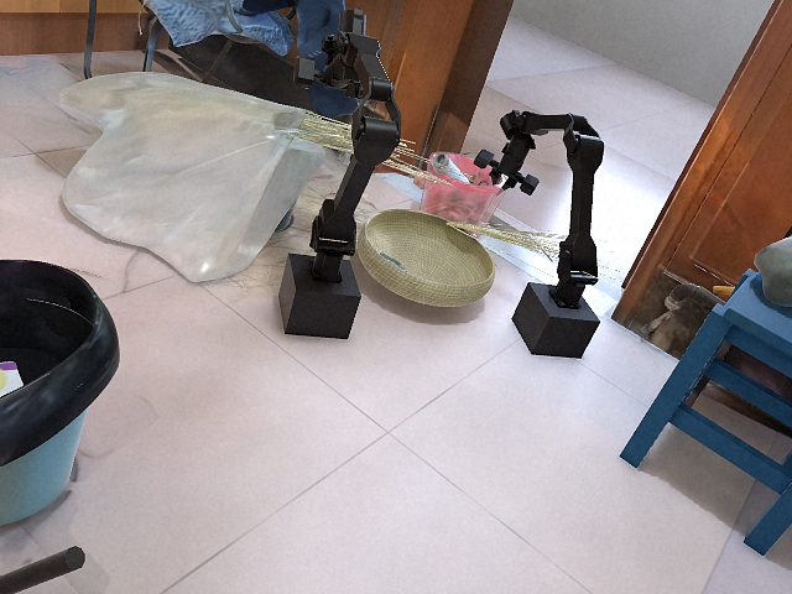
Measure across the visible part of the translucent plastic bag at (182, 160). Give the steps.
Real span: about 42.3 cm
Edges: (158, 254), (202, 84)
Span in the image = sqrt((202 - 158)^2 + (254 - 84)^2) = 176 px
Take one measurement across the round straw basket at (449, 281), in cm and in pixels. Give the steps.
Real span: about 34.2 cm
Edges: (359, 236), (493, 281)
Span in the image = sqrt((493 - 359)^2 + (281 - 236)^2) = 141 px
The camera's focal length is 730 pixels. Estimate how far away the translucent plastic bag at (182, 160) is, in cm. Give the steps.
Distance = focal length * real span / span in the image = 730 * 42.3 / 176 = 175.4 cm
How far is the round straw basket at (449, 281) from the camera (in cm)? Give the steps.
Distance = focal length * real span / span in the image = 730 * 34.2 / 141 = 177.1 cm
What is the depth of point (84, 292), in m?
1.061
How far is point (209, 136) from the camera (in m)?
1.674
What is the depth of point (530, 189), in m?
2.030
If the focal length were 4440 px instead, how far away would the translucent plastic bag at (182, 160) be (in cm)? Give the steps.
Distance = focal length * real span / span in the image = 4440 * 42.3 / 176 = 1067.1 cm
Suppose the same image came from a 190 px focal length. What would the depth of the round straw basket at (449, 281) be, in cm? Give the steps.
Distance = focal length * real span / span in the image = 190 * 34.2 / 141 = 46.1 cm
